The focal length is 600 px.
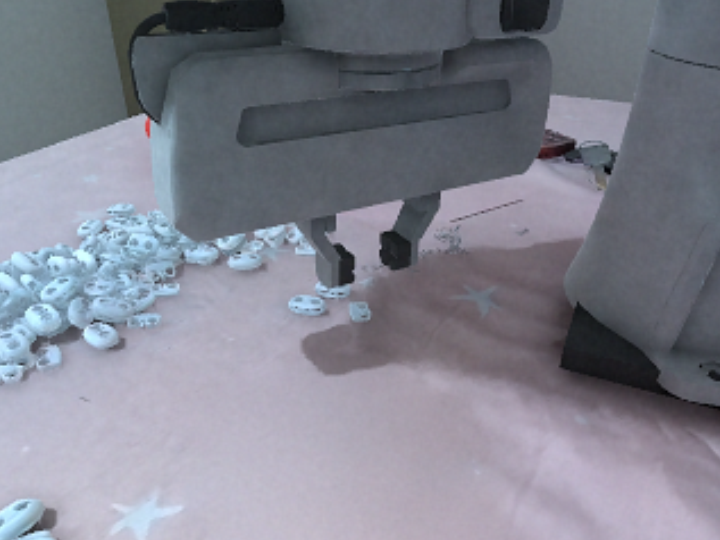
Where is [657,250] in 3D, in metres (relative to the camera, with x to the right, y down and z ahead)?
(0.145, -0.009, 0.287)

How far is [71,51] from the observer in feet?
5.304

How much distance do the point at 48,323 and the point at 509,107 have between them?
0.871 feet

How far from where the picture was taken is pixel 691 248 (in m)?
0.268

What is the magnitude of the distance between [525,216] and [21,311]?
1.164ft

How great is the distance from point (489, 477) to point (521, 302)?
14.5cm

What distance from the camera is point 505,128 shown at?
31.0cm

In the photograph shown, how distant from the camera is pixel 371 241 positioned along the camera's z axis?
43.9cm

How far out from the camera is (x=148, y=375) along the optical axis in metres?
0.309

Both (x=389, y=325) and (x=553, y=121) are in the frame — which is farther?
(x=553, y=121)

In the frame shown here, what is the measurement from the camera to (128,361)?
319 millimetres

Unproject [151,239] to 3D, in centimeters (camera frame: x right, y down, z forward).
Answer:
(-13.5, -2.0, 39.9)

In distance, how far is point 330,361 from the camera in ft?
1.042

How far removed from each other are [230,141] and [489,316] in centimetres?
18.9

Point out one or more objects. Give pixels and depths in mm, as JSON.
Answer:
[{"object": "cord lock", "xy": [3, 527], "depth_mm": 220}]

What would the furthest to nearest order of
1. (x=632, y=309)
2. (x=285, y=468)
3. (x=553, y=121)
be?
(x=553, y=121) → (x=632, y=309) → (x=285, y=468)

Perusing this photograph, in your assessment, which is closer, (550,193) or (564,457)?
(564,457)

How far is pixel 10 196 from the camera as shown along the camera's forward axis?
0.509m
